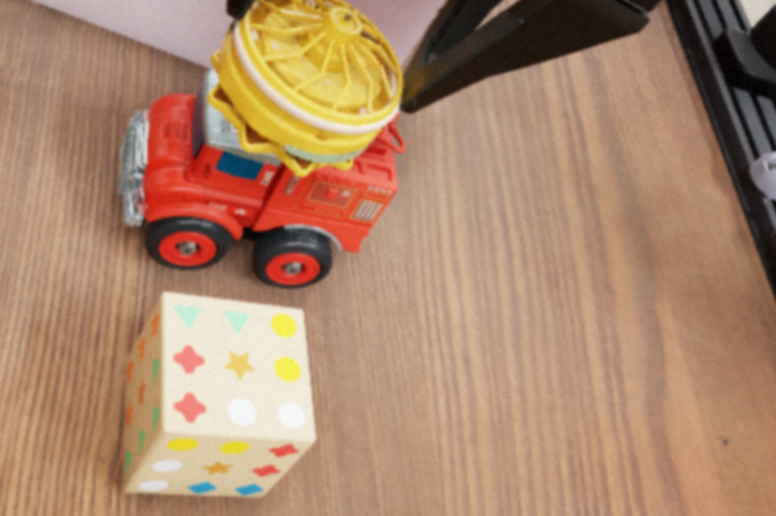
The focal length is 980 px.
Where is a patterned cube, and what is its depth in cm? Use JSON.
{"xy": [202, 416], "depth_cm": 29.6}
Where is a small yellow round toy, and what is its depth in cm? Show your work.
Position in the image: (291, 80)
Edge pixels: (243, 148), (361, 13)
Apparent span = √((361 − 243)² + (148 − 13)²) = 179 px
Real span ≈ 4.7 cm
Distance from the camera = focal length × real span ÷ apparent span = 980 × 4.7 ÷ 179 = 25.7 cm
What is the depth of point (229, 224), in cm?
36.4
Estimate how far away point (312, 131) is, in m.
0.253
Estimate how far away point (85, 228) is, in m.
0.375
